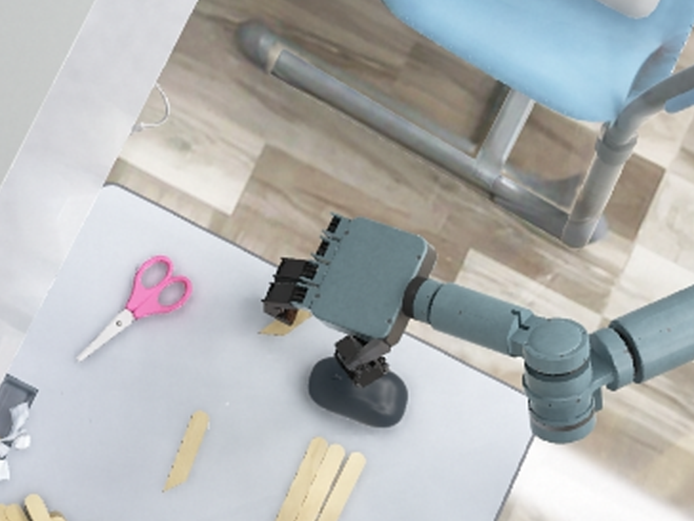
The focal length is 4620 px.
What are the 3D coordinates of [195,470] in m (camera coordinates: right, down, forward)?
(-0.147, 0.203, 4.477)

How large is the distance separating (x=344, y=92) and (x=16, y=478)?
3.312 feet

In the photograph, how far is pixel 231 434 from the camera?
449.8cm

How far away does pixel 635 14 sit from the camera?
198.59 inches

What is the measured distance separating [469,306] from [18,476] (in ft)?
1.547

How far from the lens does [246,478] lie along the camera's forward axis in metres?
4.488

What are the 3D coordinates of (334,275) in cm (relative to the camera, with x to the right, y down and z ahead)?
(-1.2, 1.5, 440.2)

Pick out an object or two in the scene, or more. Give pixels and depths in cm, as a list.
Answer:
- cut stick offcut [176,476]: 446.7 cm

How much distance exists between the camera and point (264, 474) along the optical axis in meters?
4.494

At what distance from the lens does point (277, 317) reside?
14.814ft

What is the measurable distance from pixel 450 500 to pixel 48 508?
1.323ft

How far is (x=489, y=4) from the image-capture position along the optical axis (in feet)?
16.547

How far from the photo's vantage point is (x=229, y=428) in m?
4.499

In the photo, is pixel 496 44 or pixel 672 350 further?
pixel 496 44

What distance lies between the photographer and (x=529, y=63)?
16.498 feet

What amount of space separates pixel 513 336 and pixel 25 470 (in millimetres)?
498

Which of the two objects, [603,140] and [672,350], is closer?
[672,350]
